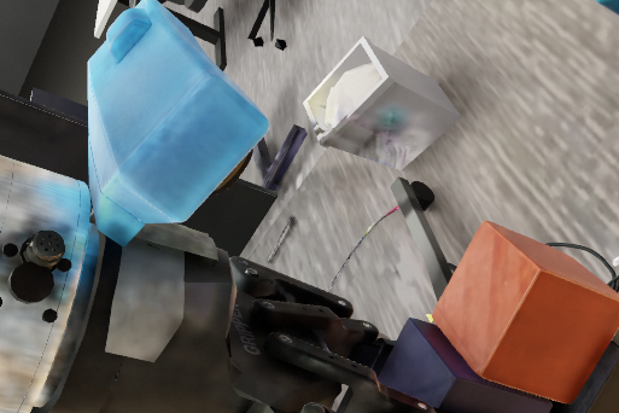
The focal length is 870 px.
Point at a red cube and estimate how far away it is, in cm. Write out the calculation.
Pixel: (523, 304)
Edges: (452, 276), (600, 357)
Apparent size = √((600 - 452)² + (357 - 276)²) = 169 px
True size ≈ 6.9 cm
Depth = focal length × true size / apparent size = 870 × 6.9 / 169 = 35.5 cm
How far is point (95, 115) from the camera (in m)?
0.282
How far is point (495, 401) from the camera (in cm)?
34.3
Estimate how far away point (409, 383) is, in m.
0.356
